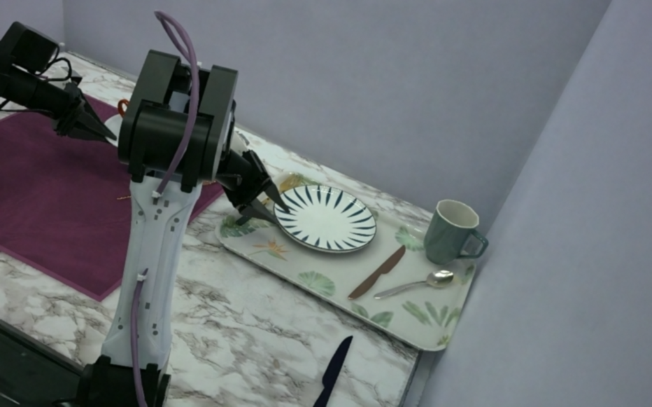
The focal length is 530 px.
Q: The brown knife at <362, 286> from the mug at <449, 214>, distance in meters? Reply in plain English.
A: Measured in 3D, the distance from the brown knife at <362, 286> to the mug at <449, 214> is 0.245 m.
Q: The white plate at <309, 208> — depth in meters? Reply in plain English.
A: The distance from the camera to the white plate at <309, 208> is 1.083 m.
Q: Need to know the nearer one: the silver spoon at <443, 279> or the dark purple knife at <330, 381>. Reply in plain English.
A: Of the silver spoon at <443, 279> and the dark purple knife at <330, 381>, the lower depth value goes to the dark purple knife.
